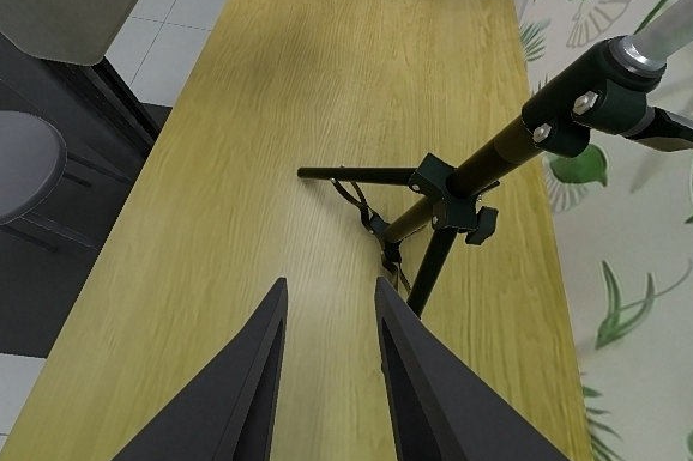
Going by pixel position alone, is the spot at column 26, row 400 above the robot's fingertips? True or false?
False.
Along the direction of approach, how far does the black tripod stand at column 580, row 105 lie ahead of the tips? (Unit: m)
Around 0.027 m to go.
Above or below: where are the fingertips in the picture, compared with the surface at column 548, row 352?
The fingertips appear above the surface at column 548, row 352 in the picture.
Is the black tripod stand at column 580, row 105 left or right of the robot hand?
Right for the black tripod stand at column 580, row 105.
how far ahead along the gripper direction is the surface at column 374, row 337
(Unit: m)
It's 0.109 m.
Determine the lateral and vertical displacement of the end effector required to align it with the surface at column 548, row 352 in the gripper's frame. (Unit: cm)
Move the gripper 27.3 cm right and 24.8 cm down.
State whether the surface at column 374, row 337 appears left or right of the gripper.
The surface at column 374, row 337? right.
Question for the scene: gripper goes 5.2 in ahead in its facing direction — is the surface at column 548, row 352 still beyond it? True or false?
False.
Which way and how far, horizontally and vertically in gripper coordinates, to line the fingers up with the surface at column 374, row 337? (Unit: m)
To line the gripper up with the surface at column 374, row 337 in its own frame, it should move 0.056 m right and 0.220 m down.
